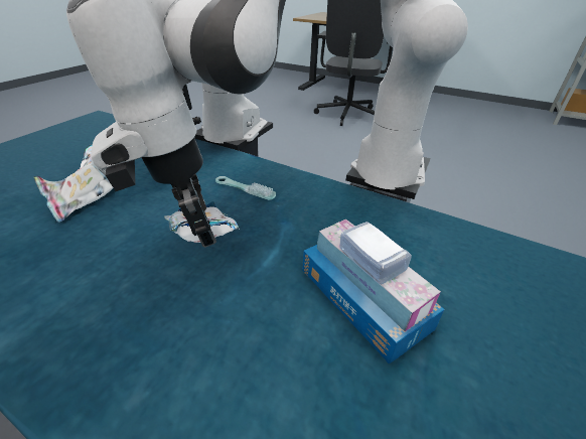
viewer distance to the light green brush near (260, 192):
77.0 cm.
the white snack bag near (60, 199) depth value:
68.2 cm.
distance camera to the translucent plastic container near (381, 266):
44.1 cm.
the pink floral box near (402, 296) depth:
44.2 cm.
